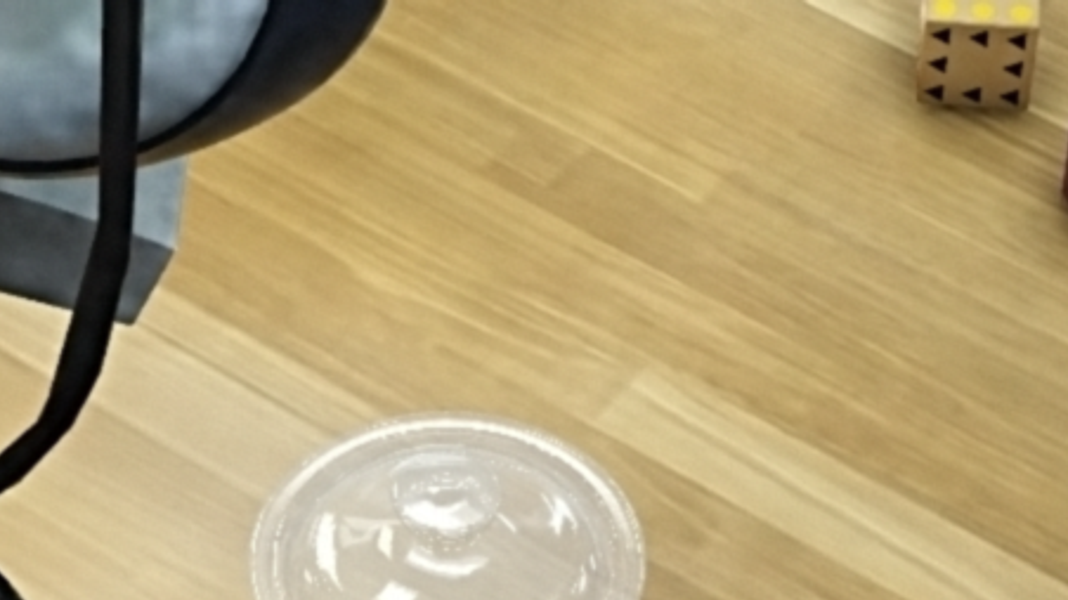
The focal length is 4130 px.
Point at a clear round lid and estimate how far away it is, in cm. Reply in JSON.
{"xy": [504, 546], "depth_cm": 96.0}
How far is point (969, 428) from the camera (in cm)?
101.7
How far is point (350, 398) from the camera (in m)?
1.018
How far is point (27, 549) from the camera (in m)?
0.983
